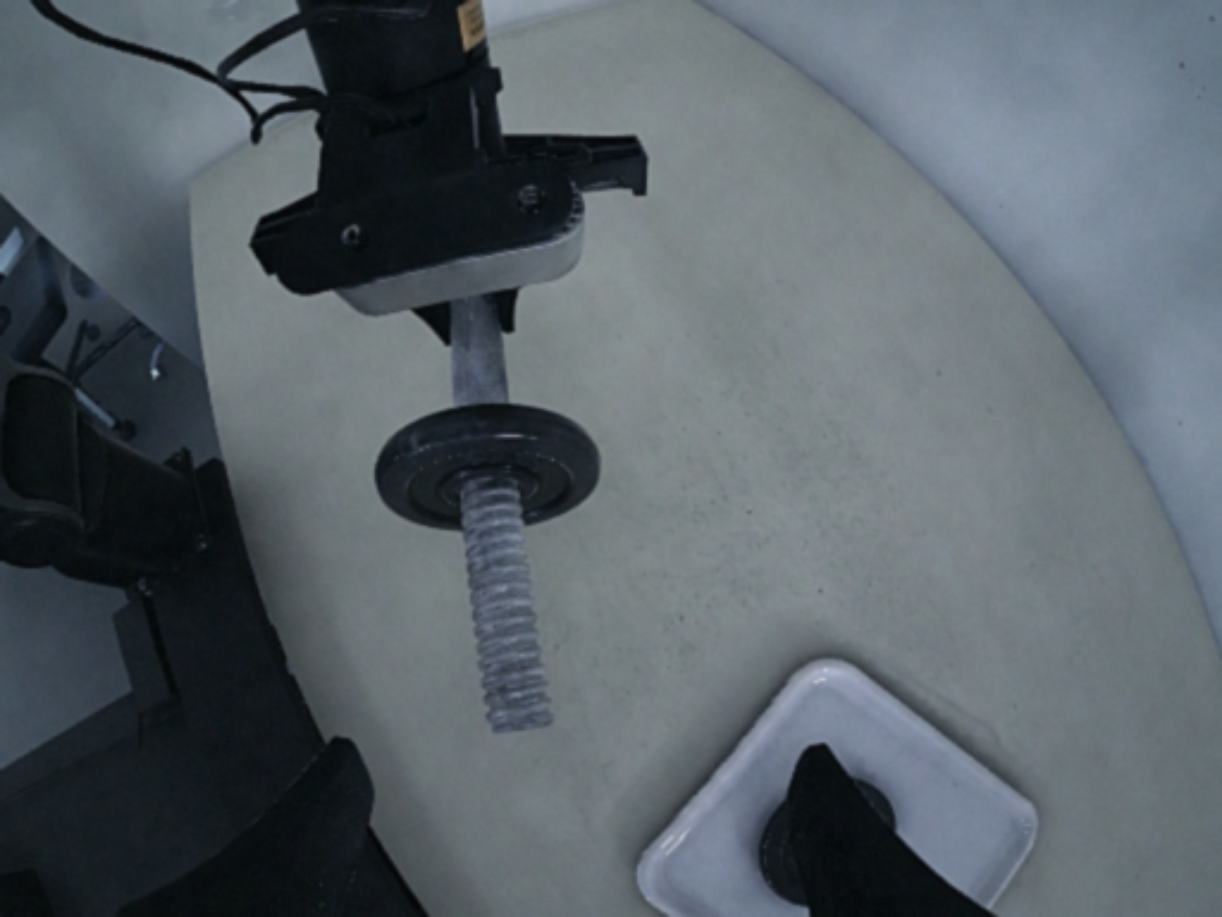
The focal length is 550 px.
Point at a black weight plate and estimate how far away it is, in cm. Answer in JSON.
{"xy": [554, 483], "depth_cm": 22.6}
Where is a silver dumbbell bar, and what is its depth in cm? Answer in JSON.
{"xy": [483, 531], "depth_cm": 20.0}
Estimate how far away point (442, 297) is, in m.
0.142
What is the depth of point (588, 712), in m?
0.309
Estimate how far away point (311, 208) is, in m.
0.185
